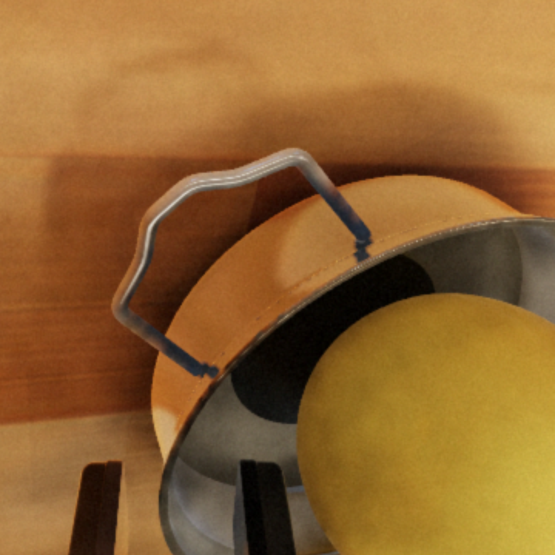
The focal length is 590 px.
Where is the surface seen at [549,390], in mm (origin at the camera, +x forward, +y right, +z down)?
(102, 41, 17)

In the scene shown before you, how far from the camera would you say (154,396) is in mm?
114

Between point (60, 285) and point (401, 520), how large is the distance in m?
0.069

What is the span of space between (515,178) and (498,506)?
69 millimetres

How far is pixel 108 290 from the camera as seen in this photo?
0.354 feet

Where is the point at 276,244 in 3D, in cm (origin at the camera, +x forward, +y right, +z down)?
(10.1, -0.1, -0.6)

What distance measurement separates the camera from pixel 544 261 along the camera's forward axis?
134 millimetres

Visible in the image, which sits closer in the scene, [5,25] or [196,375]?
[5,25]

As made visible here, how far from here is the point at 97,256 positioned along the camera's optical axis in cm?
10.3

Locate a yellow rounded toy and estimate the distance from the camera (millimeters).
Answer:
[474, 503], 97 millimeters

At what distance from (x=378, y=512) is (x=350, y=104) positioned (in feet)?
0.227

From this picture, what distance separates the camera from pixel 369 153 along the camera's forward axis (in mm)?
115

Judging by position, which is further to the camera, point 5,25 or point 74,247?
point 74,247

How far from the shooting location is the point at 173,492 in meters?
0.109

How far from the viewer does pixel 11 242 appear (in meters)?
0.094

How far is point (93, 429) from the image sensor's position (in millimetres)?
127
